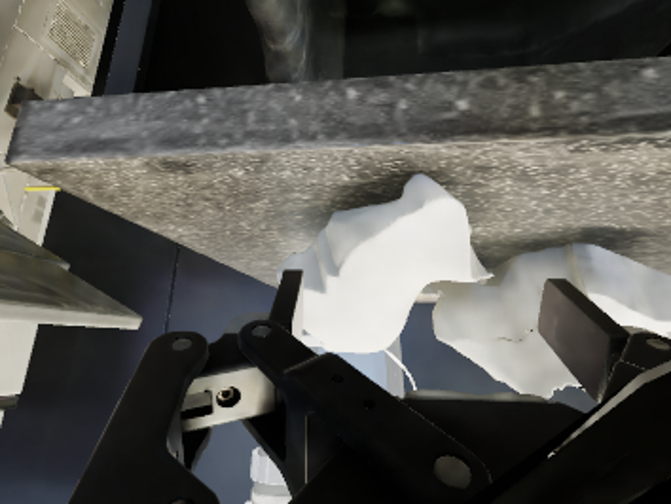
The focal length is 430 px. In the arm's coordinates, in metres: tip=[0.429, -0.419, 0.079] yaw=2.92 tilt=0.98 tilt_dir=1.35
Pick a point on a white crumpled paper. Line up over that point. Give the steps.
White crumpled paper: at (374, 260)
Where the gripper would land: (411, 156)
Offset right in the picture ≈ -0.014 m
Offset up in the picture ≈ -0.031 m
Picture right, in the arm's axes = (cos(yaw), sin(yaw)) = (cos(2.92), sin(2.92)) = (-0.976, 0.220)
Picture up, in the arm's axes = (-sin(yaw), cos(yaw)) = (-0.220, -0.976)
Move = offset right * picture right + offset up * picture up = -0.014 * (-0.976, 0.220) + (-0.031) * (-0.220, -0.976) = (0.020, 0.027) m
Goal = tip + move = (0.429, -0.419) + (0.020, 0.027) = (0.449, -0.392) m
Distance to move = sqrt(0.020^2 + 0.027^2) = 0.034 m
Lined up to begin with (within 0.02 m)? 0.034 >= 0.02, so no
